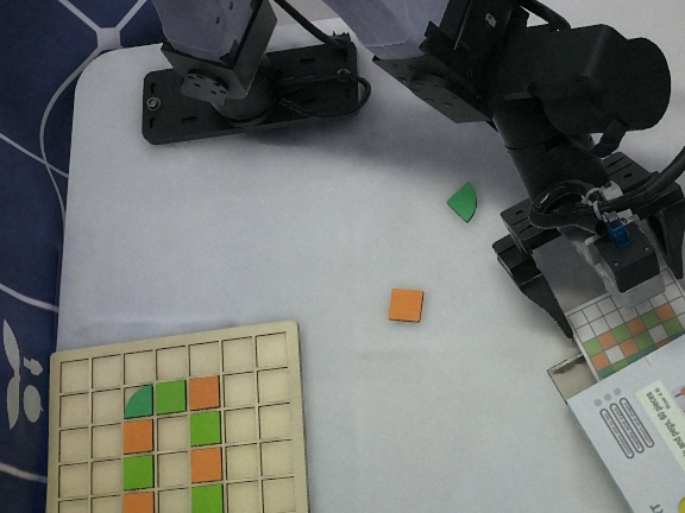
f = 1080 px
The Euclidean distance from the spot at (408, 466) to the green square tile near (203, 423) measures 17.0 centimetres.
As the crow flies, the orange square tile near (145, 438) to the spot at (287, 284) is 17.1 centimetres.
The camera sees the wooden grid board near (277, 390) at a depth of 87.2 centimetres.
Seen from the camera, the green quarter circle tile near (460, 202) lies at a depth of 88.1 centimetres.
